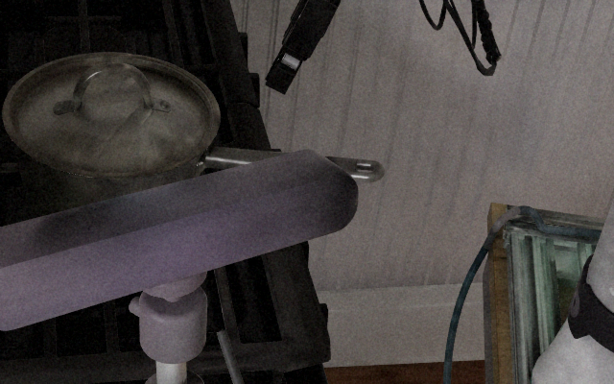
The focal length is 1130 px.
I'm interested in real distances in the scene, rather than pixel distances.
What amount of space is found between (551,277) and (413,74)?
0.724 metres

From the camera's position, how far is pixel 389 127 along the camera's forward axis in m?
1.897

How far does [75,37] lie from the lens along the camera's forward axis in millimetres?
1362

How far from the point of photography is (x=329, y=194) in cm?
49.5

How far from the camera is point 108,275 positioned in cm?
44.7

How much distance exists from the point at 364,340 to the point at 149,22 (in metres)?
0.958

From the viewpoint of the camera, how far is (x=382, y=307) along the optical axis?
2.159 meters

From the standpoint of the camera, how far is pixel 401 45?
1.795 meters

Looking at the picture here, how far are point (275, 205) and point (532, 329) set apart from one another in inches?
26.98

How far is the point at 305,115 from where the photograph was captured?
6.071 feet

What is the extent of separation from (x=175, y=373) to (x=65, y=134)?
51.5cm

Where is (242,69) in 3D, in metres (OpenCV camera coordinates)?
(-0.074, -0.139, 1.287)

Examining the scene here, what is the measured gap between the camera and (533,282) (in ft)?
3.820

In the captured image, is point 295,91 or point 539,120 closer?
point 295,91

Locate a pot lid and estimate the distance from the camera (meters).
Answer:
(44, 105), 1.025 meters

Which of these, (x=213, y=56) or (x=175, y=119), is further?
(x=213, y=56)

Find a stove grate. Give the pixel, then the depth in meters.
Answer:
[301,324], 0.983 meters

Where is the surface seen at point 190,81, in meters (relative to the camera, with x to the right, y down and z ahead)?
(-0.112, -0.106, 1.081)

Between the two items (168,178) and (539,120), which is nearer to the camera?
(168,178)
